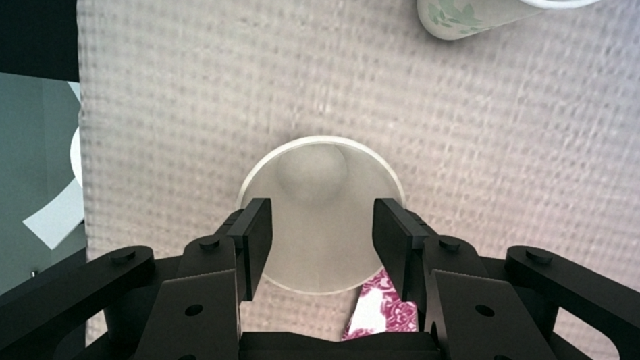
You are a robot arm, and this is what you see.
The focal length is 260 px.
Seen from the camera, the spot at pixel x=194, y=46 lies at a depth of 7.2 in.
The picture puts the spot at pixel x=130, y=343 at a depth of 2.4 in.
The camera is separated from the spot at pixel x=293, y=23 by 7.1 in.
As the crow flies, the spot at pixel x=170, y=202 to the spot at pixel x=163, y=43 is 4.6 in.
